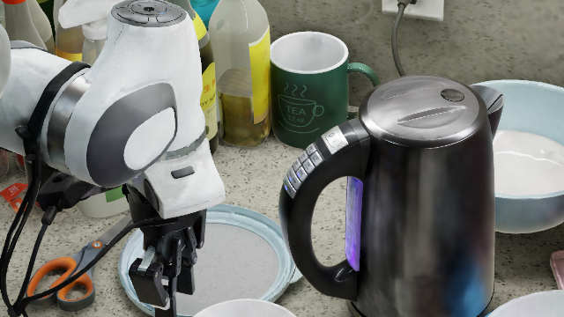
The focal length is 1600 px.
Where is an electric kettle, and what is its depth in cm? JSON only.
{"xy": [398, 162], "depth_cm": 149.4}
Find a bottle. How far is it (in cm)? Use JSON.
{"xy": [233, 38], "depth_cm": 179.4}
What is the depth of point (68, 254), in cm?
174.8
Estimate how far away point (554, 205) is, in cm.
165.7
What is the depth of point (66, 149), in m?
1.388
